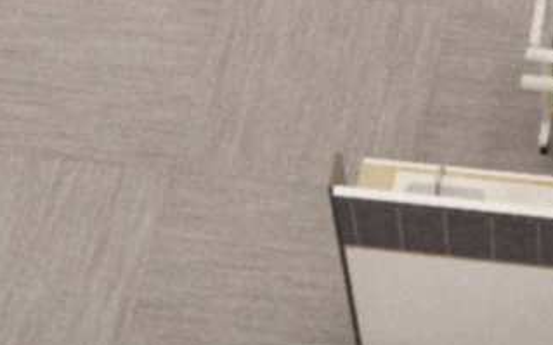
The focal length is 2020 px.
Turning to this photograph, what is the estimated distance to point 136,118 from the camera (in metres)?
5.13

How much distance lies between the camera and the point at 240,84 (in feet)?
16.92

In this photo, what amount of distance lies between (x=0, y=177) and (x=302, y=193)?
767 mm

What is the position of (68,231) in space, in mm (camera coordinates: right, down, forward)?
(-509, 145, 4961)

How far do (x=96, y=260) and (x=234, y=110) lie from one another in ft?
1.78

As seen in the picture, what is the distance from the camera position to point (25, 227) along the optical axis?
4.98 meters

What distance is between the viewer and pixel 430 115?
5028 mm

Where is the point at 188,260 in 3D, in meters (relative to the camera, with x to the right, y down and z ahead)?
(-0.213, 0.213, 4.868)

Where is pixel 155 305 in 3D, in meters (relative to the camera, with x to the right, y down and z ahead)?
(-0.288, 0.317, 4.806)

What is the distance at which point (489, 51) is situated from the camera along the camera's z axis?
16.801 ft

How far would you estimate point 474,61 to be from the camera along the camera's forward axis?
510.8cm

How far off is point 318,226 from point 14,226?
0.75 m

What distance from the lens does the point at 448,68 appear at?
510.5 cm

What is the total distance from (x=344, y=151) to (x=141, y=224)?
0.53 meters

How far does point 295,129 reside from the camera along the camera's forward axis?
5055mm

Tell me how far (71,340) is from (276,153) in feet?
2.29

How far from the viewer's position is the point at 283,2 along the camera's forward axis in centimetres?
529.6
